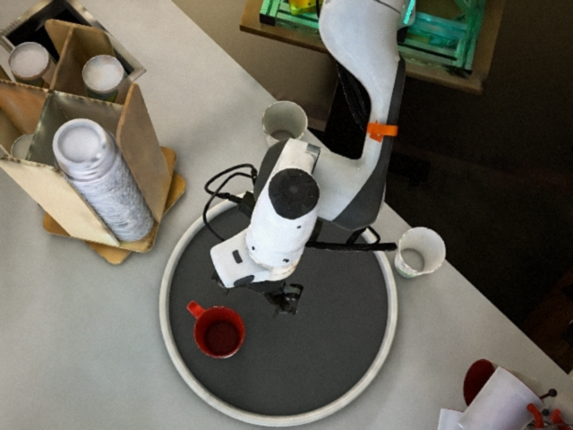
How far back from the lens is the paper cup at (414, 248)? Round it. Say it as you would aloud. Answer: five feet
Of point (433, 93) and the wooden cup holder at (44, 181), which sits deeper in the scene? Answer: point (433, 93)
Please report the distance between the lens and point (545, 120). Round it. Say it as you would aloud. Answer: eight feet
How far away does the hanging mug at (500, 399) sit from the point where this was shot? Round it. Say it as you would aloud. Answer: three feet
How far back from the lens is point (210, 76)? Round it. Say it as you would aloud. Answer: five feet
Compute the depth of point (180, 126) in camera coordinates. Round it. Say it as you would aloud. Answer: five feet
Given point (230, 365) and point (365, 43), return the one farther from the camera. Answer: point (230, 365)
